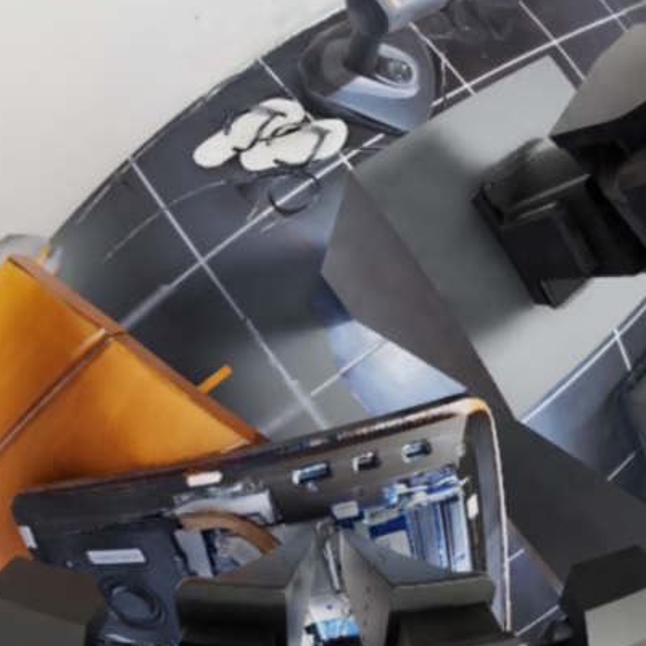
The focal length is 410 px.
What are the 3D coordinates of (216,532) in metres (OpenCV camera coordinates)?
(-0.047, 0.092, 0.158)

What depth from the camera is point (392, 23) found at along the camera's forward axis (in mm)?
499

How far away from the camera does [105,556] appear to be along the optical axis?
15.0cm

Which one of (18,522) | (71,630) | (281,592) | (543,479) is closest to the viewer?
(71,630)

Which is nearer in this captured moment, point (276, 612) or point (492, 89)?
point (276, 612)

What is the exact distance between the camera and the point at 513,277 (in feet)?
0.570

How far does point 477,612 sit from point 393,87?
105.9 cm

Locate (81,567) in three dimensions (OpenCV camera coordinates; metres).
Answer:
(-0.120, 0.121, 0.150)

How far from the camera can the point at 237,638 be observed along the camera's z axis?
0.077m

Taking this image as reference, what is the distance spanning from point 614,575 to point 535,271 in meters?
0.113

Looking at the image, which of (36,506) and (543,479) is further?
(543,479)

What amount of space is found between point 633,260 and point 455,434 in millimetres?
94

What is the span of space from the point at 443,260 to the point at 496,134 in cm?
7.0

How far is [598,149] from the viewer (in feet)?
0.293

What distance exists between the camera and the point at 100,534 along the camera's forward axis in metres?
0.149

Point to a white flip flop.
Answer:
(229, 144)

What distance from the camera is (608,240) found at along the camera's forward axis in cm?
10.1

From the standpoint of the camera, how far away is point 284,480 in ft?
0.495
